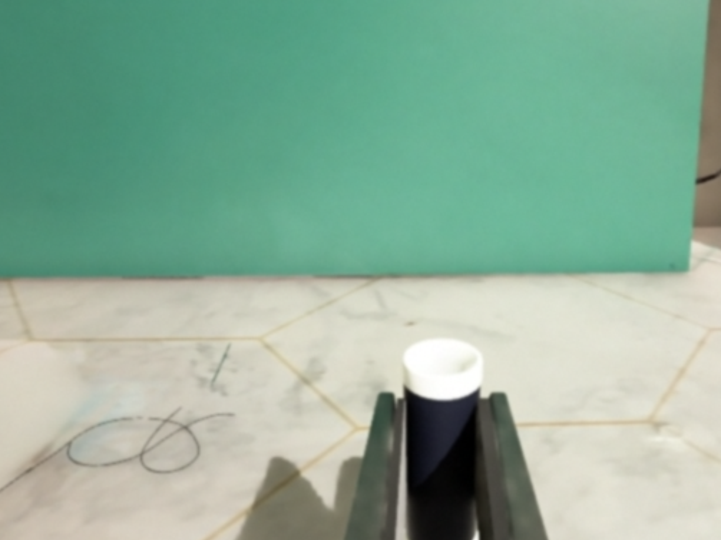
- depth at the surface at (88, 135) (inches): 16.1
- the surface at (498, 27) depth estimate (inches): 14.5
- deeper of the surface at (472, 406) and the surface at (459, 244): surface at (459, 244)
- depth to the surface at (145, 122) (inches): 15.8
